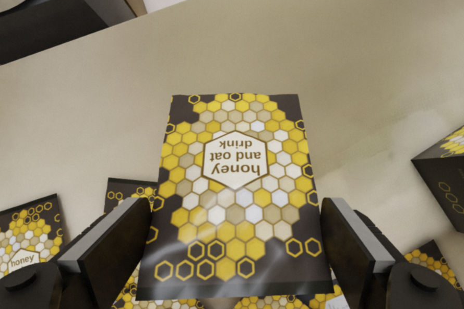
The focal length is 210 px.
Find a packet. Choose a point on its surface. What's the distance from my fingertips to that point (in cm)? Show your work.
Where the fingertips would meet: pixel (236, 214), depth: about 9.5 cm
Packet: pixel (229, 183), depth: about 9.6 cm
Forward = object depth - fingertip depth = 9.6 - 9.5 = 0.1 cm
Right of the fingertips: about -0.3 cm
Down from the fingertips: about -1.3 cm
Total distance = sqrt(forward^2 + right^2 + down^2) = sqrt(0.1^2 + (-0.3)^2 + (-1.3)^2) = 1.3 cm
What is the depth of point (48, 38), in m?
0.254
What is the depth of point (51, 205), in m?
0.204
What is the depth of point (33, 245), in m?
0.197
